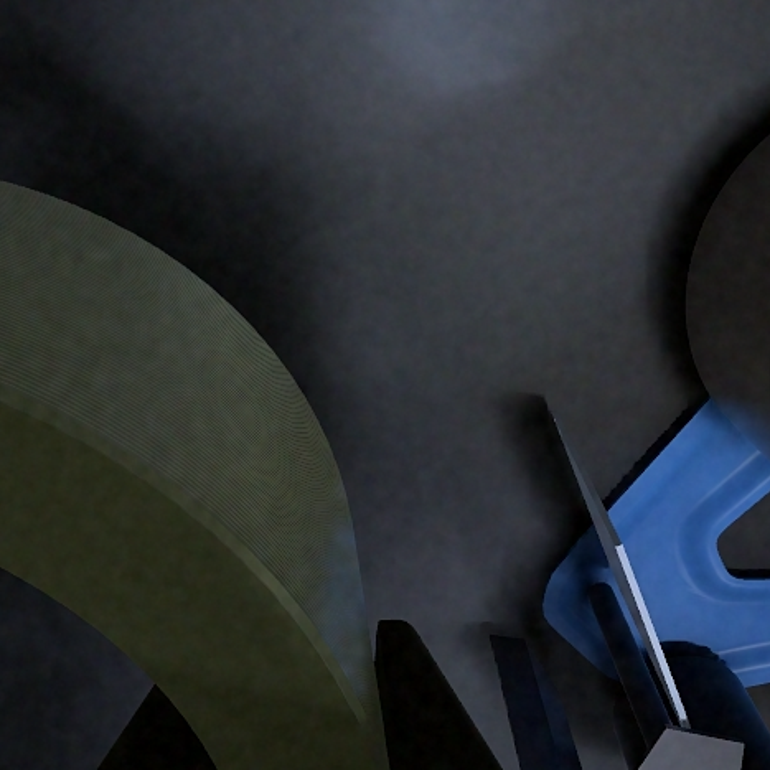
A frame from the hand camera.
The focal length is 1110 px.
### How far away along the pointing direction is the tape core from the gripper fingertips, in centimeters? Number only.
10.6

### Is the tape core on the left or right of the gripper as seen in the photo?
right

